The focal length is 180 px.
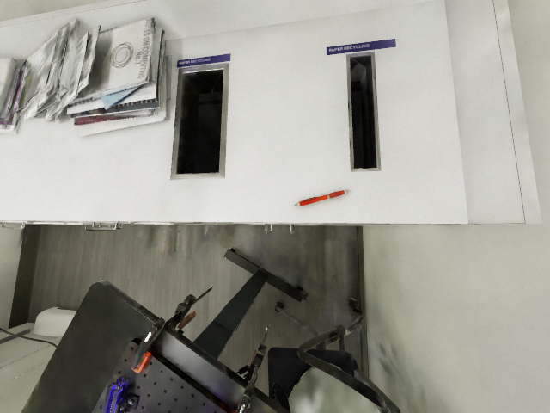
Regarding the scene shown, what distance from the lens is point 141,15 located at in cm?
50.1

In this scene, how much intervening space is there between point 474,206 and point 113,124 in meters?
0.982

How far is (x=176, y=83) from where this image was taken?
21.51 inches

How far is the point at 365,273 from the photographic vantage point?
1088 millimetres

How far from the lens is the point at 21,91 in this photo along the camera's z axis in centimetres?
60.5

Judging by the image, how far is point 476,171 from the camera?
1.240ft

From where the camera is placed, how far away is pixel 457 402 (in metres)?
0.453

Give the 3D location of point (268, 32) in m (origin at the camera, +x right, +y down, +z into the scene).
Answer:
(-0.019, -0.508, 0.521)

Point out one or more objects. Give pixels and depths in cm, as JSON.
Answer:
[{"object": "crumpled grey sheets", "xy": [42, 64], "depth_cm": 53.6}, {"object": "office chair", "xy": [291, 370], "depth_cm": 73.4}, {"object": "thin magazine", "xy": [6, 107], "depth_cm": 59.7}]

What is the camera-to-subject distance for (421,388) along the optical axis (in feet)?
1.931

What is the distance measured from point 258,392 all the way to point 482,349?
0.490 meters

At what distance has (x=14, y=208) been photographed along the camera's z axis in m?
0.582

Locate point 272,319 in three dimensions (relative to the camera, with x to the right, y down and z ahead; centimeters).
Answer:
(-1.5, 79.0, 124.8)

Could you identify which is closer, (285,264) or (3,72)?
(3,72)

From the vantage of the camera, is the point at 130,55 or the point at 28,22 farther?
the point at 28,22

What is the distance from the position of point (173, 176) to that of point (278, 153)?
12.18 inches

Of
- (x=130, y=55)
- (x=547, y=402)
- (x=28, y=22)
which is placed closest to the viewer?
(x=547, y=402)

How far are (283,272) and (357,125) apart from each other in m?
1.014
